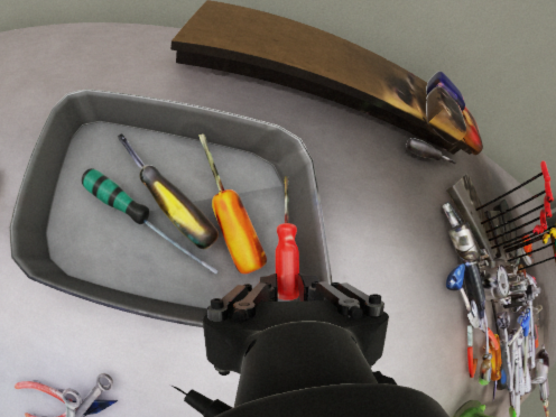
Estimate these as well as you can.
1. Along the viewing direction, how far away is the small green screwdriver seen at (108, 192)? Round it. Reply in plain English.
The camera sees the small green screwdriver seen at (108, 192) at a depth of 23 cm.
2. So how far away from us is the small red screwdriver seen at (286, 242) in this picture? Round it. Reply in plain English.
The small red screwdriver seen at (286, 242) sits 22 cm from the camera.
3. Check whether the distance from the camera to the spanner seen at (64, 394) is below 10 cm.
No.
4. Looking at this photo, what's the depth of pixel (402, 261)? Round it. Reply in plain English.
From where the picture was taken, pixel (402, 261) is about 35 cm away.
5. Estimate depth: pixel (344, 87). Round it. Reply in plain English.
Relative to the camera, pixel (344, 87) sits at a depth of 38 cm.
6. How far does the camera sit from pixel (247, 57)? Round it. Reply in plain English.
Seen from the camera, pixel (247, 57) lies at a depth of 34 cm.
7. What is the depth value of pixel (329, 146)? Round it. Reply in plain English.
The range from the camera to pixel (329, 146) is 40 cm.
